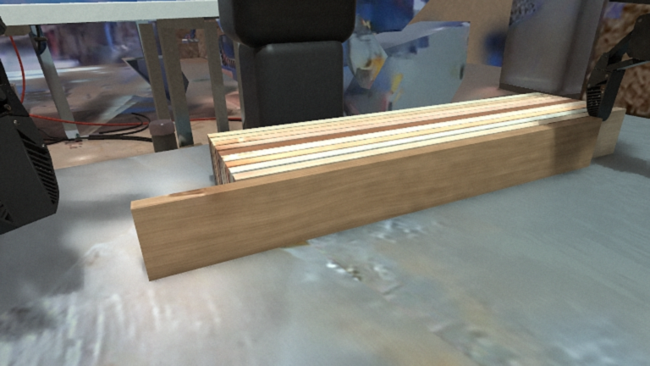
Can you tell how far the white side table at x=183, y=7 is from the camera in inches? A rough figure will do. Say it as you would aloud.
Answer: forty inches
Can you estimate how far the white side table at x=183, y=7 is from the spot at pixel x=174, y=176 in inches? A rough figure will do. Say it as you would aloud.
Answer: twenty-nine inches
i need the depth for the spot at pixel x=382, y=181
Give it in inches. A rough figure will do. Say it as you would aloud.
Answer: fourteen inches
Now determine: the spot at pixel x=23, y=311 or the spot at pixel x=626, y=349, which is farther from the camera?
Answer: the spot at pixel x=23, y=311
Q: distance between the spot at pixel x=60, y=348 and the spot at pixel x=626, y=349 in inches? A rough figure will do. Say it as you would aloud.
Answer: thirteen inches
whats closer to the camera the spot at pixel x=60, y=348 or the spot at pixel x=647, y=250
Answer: the spot at pixel x=60, y=348
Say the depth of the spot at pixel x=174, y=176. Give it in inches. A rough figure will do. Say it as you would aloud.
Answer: nineteen inches
